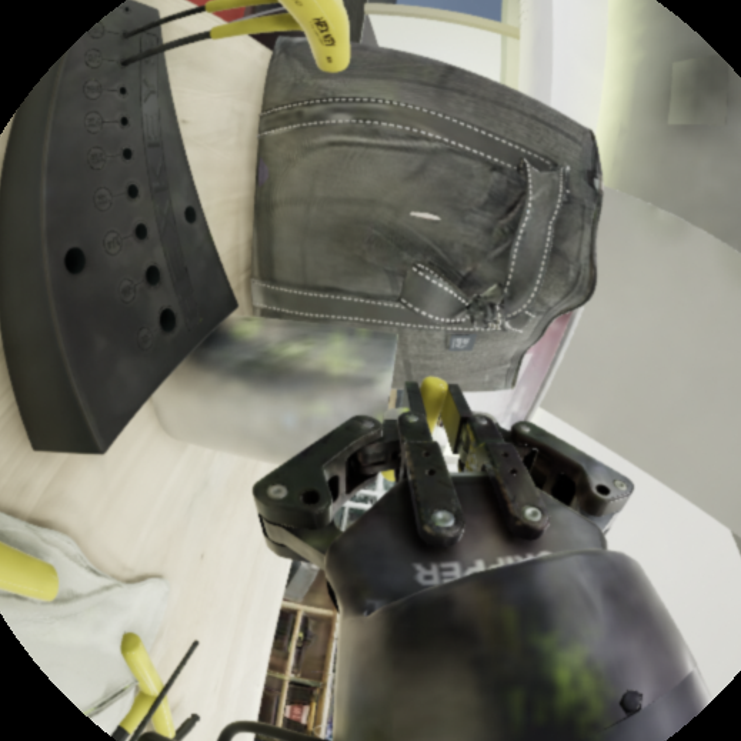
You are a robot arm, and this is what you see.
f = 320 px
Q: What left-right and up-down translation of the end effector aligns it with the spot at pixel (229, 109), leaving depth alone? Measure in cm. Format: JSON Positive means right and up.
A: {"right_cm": -14.4, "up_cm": 20.7}
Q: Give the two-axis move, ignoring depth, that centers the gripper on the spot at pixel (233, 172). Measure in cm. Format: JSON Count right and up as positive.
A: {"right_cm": -14.9, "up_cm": 15.7}
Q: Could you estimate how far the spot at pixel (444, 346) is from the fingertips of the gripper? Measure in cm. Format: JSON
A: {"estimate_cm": 13.4}
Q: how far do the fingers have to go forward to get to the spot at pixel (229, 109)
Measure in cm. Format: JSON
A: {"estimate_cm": 7.6}
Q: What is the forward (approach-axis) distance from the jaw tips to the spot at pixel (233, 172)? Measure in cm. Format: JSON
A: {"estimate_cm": 10.1}
